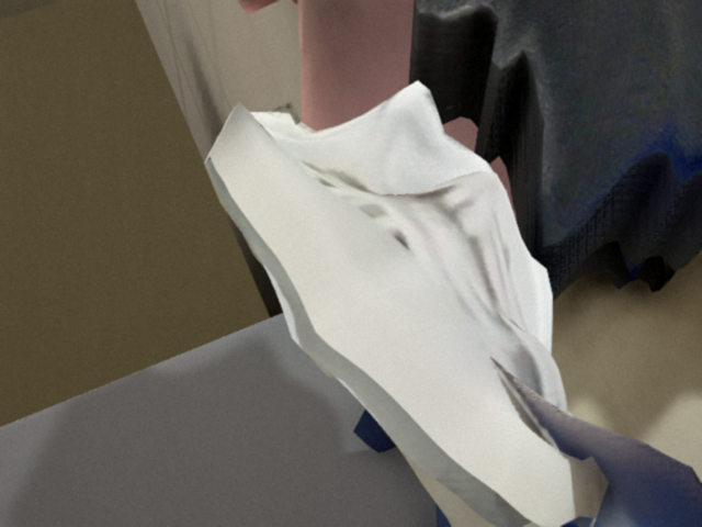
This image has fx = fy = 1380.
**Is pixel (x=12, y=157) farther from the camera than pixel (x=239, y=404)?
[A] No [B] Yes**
[B] Yes

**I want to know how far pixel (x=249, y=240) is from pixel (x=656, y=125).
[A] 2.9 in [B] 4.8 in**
[B] 4.8 in

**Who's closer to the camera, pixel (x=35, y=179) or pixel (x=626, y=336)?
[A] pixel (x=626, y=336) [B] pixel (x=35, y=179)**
[A] pixel (x=626, y=336)

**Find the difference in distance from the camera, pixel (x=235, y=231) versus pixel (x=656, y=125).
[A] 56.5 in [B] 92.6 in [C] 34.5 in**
[C] 34.5 in

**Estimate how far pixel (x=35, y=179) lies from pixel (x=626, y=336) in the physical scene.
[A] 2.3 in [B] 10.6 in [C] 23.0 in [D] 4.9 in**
[C] 23.0 in

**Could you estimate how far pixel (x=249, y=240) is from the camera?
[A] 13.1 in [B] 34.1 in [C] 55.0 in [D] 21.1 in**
[A] 13.1 in

